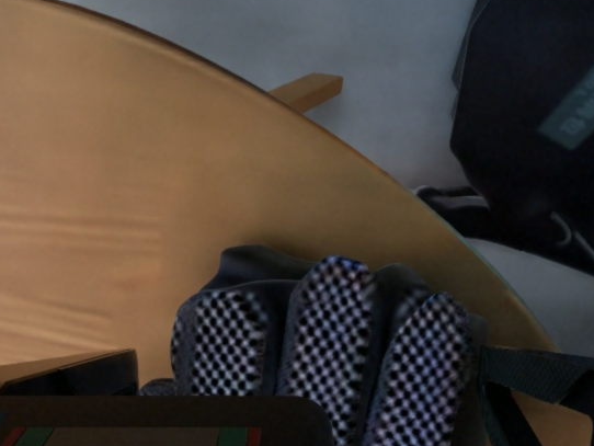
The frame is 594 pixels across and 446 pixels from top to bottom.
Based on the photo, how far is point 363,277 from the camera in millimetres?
165

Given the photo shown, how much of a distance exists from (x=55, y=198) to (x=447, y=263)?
0.127 metres

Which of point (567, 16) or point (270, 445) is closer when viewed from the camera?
point (270, 445)

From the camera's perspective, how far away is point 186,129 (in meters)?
0.181

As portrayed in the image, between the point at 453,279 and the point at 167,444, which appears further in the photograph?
the point at 453,279

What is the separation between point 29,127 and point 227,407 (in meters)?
0.131

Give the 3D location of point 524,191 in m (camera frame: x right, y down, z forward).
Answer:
(0.245, -0.034, 0.662)

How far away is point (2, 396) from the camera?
8.9 cm

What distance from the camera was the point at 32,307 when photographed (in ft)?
0.679

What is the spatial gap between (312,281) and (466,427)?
0.062 meters

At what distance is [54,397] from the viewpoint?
89mm

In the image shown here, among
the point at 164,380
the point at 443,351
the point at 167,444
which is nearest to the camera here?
the point at 167,444

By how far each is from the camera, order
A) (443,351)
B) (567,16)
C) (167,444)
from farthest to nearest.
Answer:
(567,16) > (443,351) > (167,444)

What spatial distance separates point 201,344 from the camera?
0.167 metres

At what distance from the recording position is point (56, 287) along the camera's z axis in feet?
0.668

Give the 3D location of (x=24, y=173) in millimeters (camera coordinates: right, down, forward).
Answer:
(-85, -15, 188)

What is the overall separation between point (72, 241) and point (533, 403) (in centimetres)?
16.8

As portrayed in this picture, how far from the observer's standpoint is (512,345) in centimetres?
20.6

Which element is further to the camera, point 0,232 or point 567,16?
point 567,16

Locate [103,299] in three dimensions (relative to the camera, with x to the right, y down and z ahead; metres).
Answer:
(-0.066, 0.026, 0.205)

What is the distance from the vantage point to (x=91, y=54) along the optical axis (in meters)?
0.174

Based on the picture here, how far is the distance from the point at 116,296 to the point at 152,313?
0.014m

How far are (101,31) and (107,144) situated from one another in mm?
33
